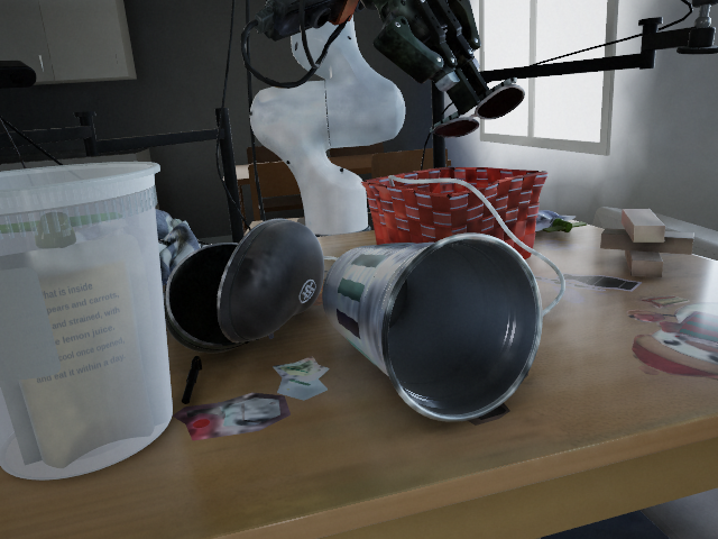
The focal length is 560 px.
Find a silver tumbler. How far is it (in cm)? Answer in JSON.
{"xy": [461, 316], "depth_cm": 35.2}
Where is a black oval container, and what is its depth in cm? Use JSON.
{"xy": [287, 279], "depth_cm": 37.9}
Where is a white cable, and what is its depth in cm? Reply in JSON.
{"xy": [430, 181], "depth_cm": 46.7}
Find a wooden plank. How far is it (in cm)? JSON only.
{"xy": [614, 241], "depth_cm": 51.9}
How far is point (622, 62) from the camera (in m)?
1.015
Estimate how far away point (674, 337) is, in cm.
36.8
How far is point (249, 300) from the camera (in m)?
0.348
